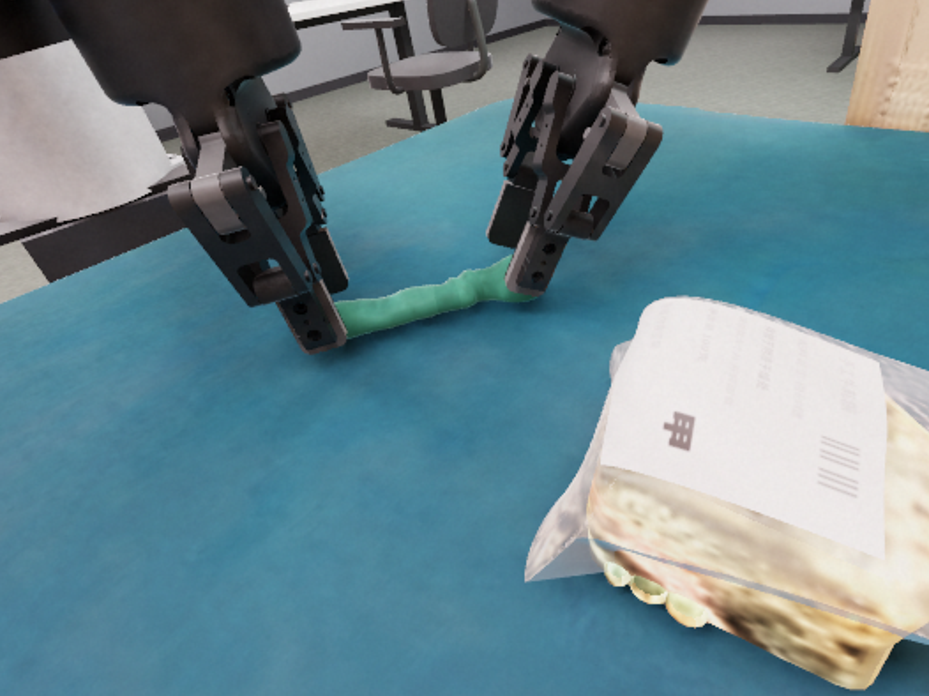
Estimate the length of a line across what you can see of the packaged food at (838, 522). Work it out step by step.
Real size ≈ 8.9 cm
Endpoints: (794, 665), (890, 358)
Size in the image = √((890 - 794)² + (665 - 358)²) = 322 px
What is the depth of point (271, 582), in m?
0.181
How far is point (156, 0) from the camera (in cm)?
17.3
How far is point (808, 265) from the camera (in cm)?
30.4
